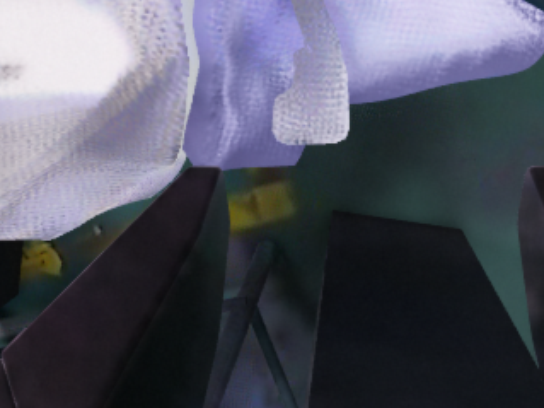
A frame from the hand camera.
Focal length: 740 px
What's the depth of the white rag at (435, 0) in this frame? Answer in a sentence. The white rag at (435, 0) lies at roughly 23.2 centimetres from the camera.
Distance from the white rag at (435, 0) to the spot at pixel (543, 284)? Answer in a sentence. The spot at pixel (543, 284) and the white rag at (435, 0) sit about 17.0 centimetres from each other.
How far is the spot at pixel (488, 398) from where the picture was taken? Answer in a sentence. Looking through the camera, the spot at pixel (488, 398) is about 41.4 centimetres away.
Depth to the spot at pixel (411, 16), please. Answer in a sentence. Along the camera's viewing axis, the spot at pixel (411, 16) is 23.4 centimetres out.
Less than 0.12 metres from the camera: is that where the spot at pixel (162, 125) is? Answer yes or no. no
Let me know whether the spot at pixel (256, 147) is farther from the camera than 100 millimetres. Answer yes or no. yes
